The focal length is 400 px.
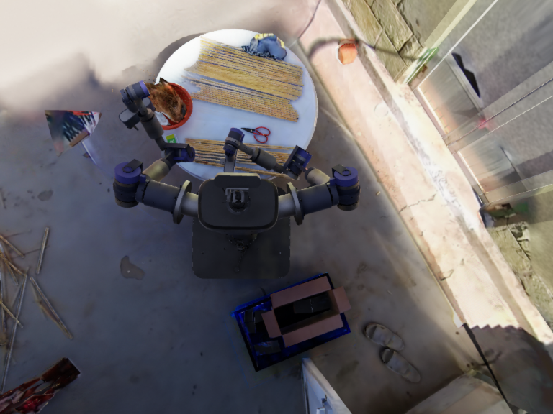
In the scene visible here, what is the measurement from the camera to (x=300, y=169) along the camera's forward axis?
191.8 centimetres

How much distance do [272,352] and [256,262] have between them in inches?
27.20

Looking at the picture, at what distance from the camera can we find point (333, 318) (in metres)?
2.41

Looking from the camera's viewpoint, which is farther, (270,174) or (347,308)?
(347,308)

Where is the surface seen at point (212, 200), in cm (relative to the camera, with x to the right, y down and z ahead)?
(-23.5, -2.3, 148.1)

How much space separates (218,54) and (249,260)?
1179mm

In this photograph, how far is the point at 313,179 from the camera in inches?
70.28

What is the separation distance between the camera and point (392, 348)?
2710mm

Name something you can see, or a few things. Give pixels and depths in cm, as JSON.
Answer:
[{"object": "grey slipper", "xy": [394, 342], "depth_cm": 271.7}, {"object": "cardboard box", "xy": [325, 320], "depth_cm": 240.6}]

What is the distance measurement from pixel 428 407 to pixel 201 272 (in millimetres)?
1695

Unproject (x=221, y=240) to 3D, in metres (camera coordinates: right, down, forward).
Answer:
(-0.324, 0.197, 2.362)

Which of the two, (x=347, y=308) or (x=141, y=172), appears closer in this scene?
(x=141, y=172)

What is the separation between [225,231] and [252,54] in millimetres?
1161

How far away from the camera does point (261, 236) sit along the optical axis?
238.3 cm

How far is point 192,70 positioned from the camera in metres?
2.19

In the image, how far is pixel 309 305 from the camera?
103.63 inches

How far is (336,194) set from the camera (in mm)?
1575

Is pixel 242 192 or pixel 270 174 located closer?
pixel 242 192
